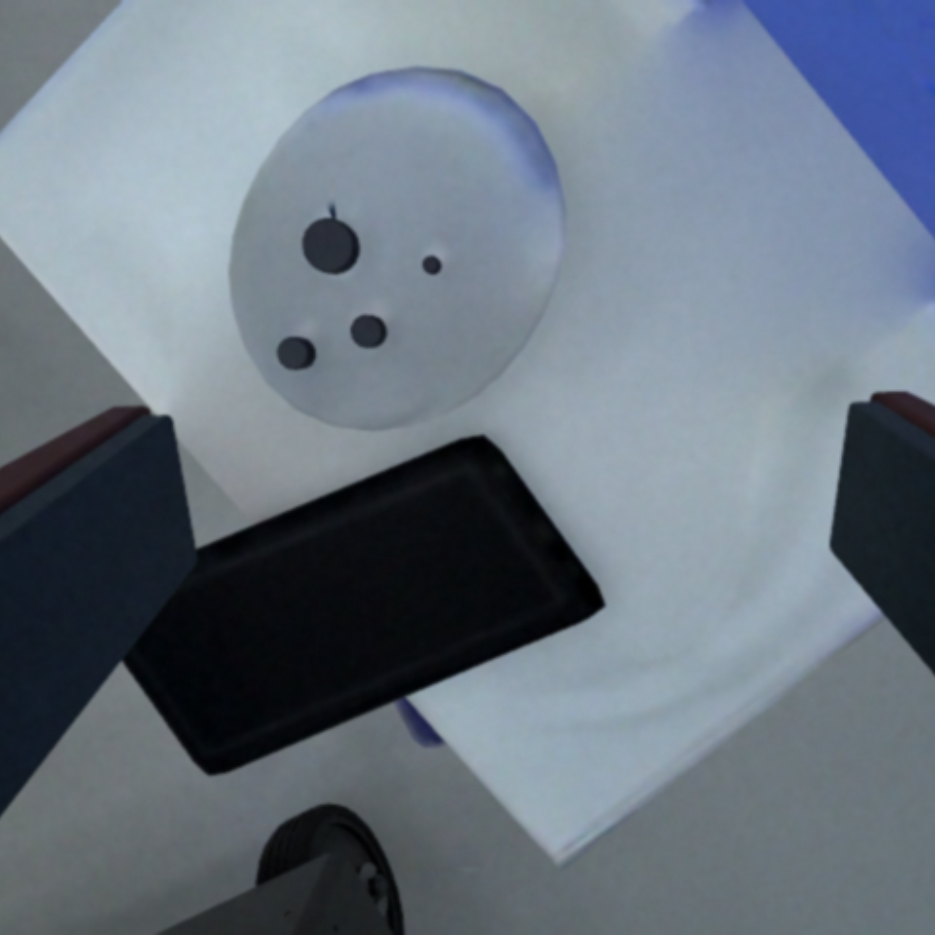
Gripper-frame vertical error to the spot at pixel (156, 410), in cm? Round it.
3 centimeters down
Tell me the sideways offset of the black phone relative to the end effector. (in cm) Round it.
6 centimeters left
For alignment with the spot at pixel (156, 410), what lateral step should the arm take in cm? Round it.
11 centimeters left
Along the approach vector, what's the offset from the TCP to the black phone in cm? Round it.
10 centimeters
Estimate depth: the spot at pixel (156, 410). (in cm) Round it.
24 centimeters
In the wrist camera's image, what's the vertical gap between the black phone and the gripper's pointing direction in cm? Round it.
9 centimeters down
